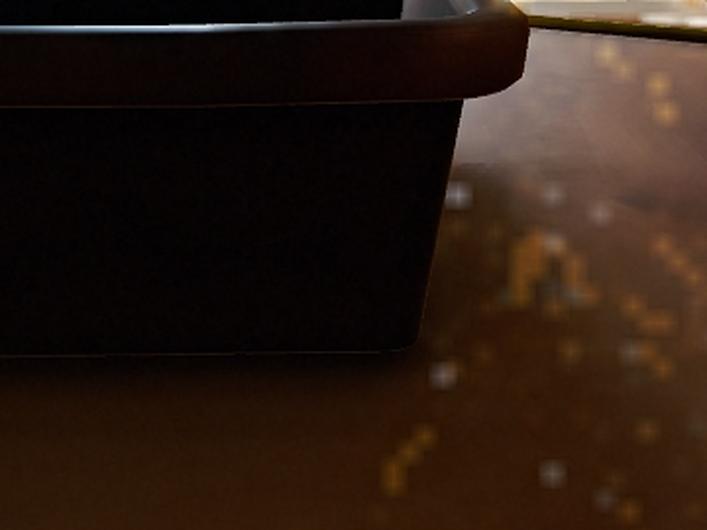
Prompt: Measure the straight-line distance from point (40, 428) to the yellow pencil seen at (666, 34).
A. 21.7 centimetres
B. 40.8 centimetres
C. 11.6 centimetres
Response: B

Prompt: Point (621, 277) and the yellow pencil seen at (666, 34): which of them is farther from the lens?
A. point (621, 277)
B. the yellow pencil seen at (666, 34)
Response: B

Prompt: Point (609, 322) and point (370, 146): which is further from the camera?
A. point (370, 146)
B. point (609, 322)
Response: B

